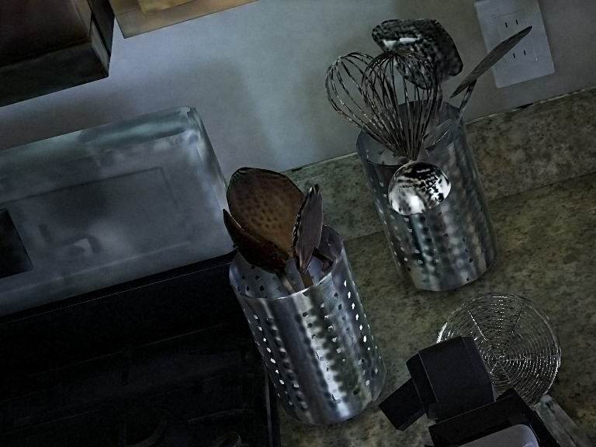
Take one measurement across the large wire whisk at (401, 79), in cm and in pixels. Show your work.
Actual size ≈ 9.3 cm
Edges: (384, 133), (411, 50)
Apparent size = √((411 - 384)² + (133 - 50)²) = 87 px
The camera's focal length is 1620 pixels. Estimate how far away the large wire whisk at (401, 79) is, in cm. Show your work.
Distance from the camera = focal length × actual size / apparent size = 1620 × 9.3 / 87 = 173.2 cm
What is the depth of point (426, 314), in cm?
177.5
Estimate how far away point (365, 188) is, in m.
1.882
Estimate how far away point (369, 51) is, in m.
1.810
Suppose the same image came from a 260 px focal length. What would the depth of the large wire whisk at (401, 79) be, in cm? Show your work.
Distance from the camera = focal length × actual size / apparent size = 260 × 9.3 / 87 = 27.8 cm
